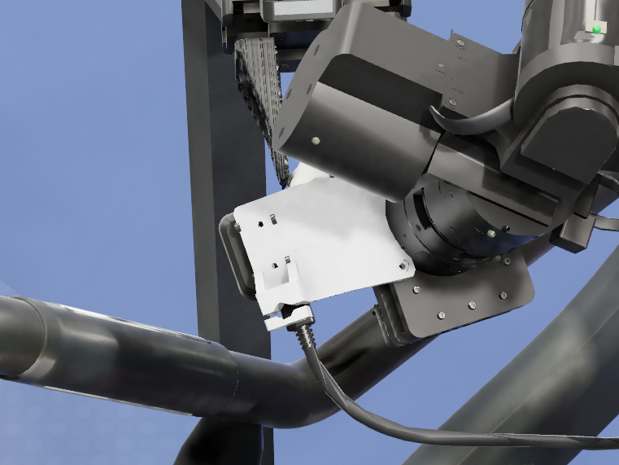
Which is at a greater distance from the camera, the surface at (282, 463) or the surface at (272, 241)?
the surface at (282, 463)

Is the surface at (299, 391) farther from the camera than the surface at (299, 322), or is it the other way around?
the surface at (299, 391)

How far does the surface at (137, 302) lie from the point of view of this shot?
3.38 metres

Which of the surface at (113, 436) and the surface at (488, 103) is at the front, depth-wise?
the surface at (488, 103)

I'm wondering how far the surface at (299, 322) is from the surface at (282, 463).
1.78 metres

